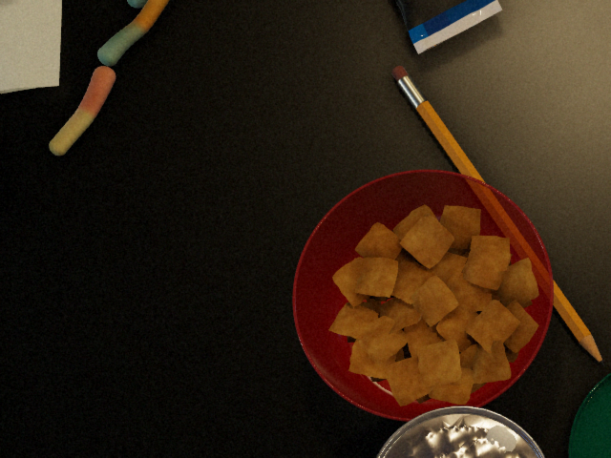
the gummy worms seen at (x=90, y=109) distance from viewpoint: 116.9 centimeters
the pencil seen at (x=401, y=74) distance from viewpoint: 114.9 centimeters
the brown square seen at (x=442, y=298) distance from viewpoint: 109.1 centimeters
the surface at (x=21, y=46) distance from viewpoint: 119.1 centimeters
